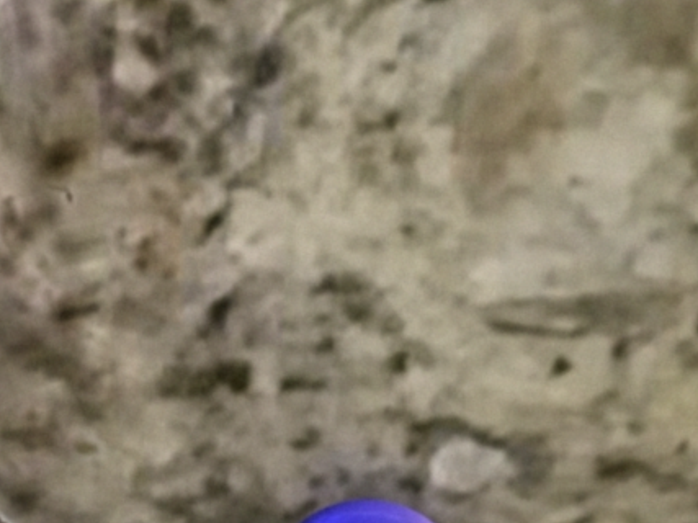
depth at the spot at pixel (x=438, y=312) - 15.4 cm
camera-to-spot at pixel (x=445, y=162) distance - 14.7 cm
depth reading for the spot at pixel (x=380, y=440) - 16.0 cm
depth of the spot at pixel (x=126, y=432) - 16.2 cm
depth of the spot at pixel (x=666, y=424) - 15.7 cm
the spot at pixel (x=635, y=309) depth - 15.2 cm
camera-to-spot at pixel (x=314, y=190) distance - 14.9 cm
